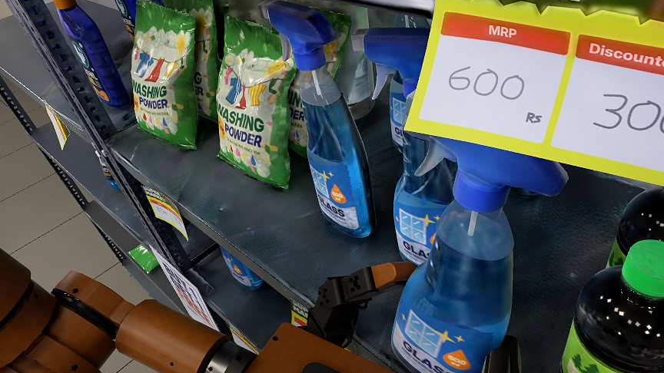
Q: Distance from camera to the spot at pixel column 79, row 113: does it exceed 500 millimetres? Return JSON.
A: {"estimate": true}
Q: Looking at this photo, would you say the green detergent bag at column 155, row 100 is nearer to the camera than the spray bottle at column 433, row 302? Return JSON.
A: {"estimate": false}
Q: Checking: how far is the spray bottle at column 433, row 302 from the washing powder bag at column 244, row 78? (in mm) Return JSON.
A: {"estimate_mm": 442}
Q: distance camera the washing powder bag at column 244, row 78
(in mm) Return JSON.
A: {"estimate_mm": 646}
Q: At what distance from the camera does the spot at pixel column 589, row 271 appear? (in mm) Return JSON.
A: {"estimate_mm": 480}
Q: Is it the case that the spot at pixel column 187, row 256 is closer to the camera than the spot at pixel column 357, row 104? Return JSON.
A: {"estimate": false}
